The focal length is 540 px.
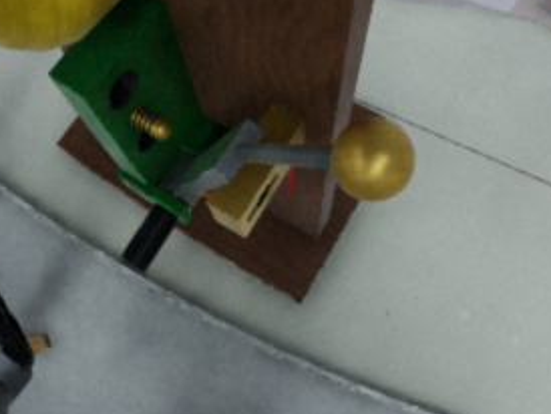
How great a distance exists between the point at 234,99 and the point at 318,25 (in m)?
0.075

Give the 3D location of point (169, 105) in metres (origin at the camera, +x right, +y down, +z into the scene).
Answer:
(-0.039, -0.036, 0.192)

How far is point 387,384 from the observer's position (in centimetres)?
30.2

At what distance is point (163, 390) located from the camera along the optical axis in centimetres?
30.1

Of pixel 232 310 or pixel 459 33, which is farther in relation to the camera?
pixel 459 33

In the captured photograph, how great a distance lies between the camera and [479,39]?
36.4 centimetres

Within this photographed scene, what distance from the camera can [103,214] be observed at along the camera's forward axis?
1.105ft

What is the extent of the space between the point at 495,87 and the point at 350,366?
214 mm

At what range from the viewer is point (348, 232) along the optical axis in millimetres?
328

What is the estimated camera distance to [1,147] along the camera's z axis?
1.155ft

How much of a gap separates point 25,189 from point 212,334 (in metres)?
0.158

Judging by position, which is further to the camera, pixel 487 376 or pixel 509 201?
pixel 509 201

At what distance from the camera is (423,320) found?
311 millimetres

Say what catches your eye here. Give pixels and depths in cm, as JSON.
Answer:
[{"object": "armature", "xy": [369, 161], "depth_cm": 9.2}]

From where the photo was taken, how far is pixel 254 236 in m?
0.313

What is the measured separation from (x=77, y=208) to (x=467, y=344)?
25.5 centimetres

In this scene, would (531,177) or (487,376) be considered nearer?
(487,376)

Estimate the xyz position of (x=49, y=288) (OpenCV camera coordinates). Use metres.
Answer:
(-0.141, 0.054, 0.320)
